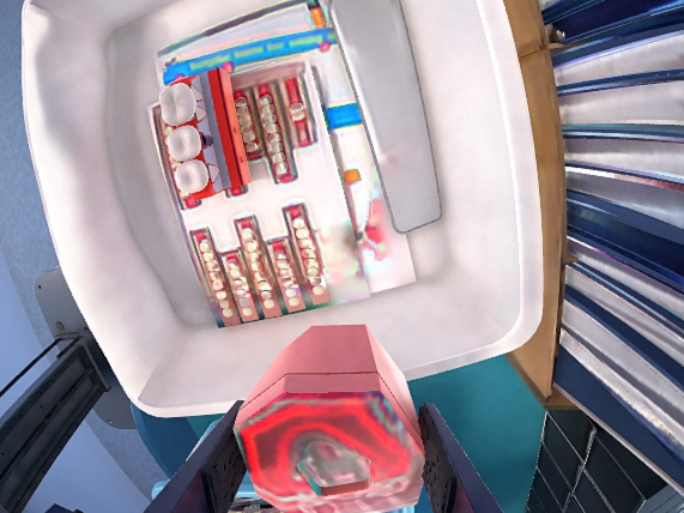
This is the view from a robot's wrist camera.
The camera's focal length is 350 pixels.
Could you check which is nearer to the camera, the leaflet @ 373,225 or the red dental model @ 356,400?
red dental model
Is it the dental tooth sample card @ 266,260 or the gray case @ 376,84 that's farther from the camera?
dental tooth sample card
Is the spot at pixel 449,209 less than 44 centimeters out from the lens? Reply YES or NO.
YES
